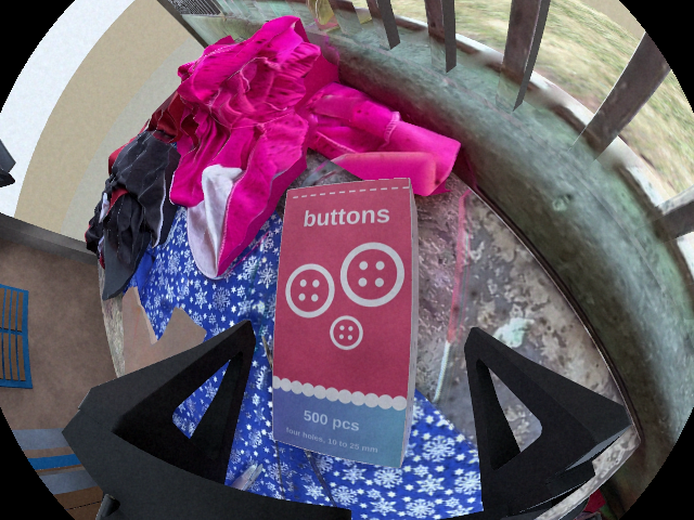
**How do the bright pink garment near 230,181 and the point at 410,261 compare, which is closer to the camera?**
The point at 410,261.

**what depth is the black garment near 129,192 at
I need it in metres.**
Approx. 0.303 m.

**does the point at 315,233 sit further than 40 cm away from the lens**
No.

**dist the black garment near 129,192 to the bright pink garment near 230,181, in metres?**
Approx. 0.233 m.

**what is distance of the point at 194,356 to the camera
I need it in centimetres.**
Approx. 6.9 cm.

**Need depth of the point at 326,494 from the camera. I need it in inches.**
Approx. 6.7 in.

